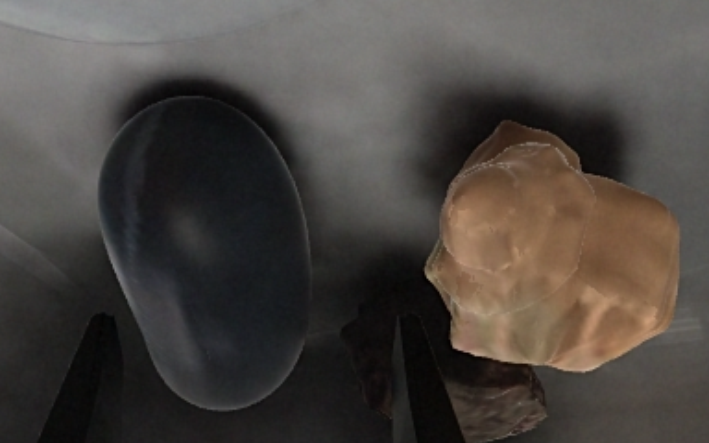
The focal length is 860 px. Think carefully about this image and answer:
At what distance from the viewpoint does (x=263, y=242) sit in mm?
98

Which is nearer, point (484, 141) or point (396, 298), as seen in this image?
point (484, 141)

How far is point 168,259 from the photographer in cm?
9.4

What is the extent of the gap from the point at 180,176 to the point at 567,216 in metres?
0.042

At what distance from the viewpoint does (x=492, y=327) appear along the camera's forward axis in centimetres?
9.9

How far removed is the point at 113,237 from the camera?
3.79 inches

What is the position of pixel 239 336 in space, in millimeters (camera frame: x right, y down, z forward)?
(-14, 14, 106)

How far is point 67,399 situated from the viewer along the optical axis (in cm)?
10.9

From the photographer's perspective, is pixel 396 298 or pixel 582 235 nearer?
pixel 582 235

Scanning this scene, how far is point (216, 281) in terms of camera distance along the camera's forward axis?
0.319ft

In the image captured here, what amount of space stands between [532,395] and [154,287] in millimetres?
69

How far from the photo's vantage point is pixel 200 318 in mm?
101

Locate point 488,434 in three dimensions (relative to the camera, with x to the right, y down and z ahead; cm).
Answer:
(2.3, 3.7, 15.3)

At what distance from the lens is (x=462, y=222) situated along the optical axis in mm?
88

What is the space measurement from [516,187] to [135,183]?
4.0 centimetres

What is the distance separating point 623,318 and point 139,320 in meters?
0.059

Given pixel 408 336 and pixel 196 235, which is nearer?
pixel 196 235
